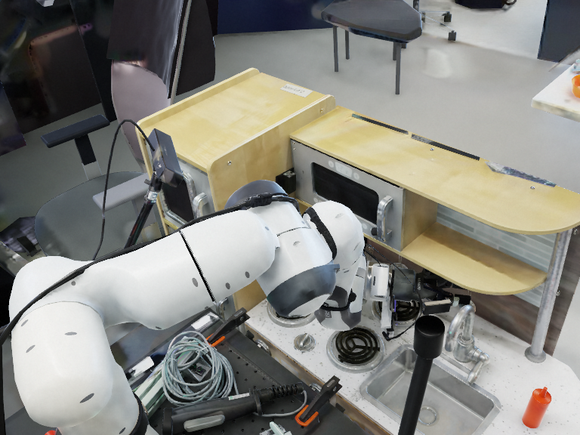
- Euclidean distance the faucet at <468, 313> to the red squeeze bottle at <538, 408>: 22 cm
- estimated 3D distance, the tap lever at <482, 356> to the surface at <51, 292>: 90 cm
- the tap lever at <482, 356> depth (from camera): 124 cm
